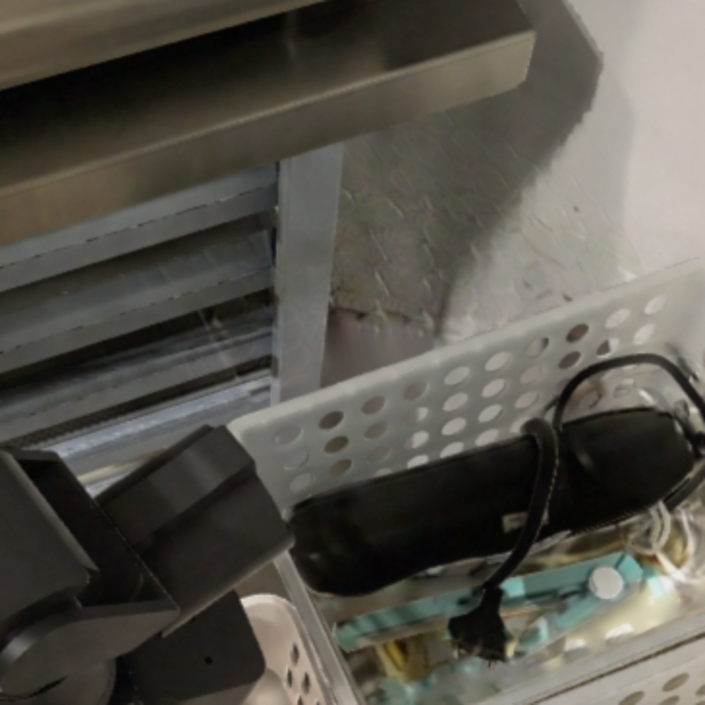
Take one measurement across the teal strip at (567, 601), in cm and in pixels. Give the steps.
Physical size ≈ 3.4 cm
Edges: (549, 569), (581, 625)
Apparent size = √((581 - 549)² + (625 - 569)²) = 64 px
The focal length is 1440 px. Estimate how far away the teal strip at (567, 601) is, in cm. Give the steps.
Distance from the camera = focal length × physical size / apparent size = 1440 × 3.4 / 64 = 76.5 cm
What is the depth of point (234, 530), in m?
0.515
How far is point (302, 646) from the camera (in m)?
0.722
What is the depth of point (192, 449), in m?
0.508
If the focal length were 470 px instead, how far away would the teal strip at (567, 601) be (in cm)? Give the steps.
Distance from the camera = focal length × physical size / apparent size = 470 × 3.4 / 64 = 25.0 cm
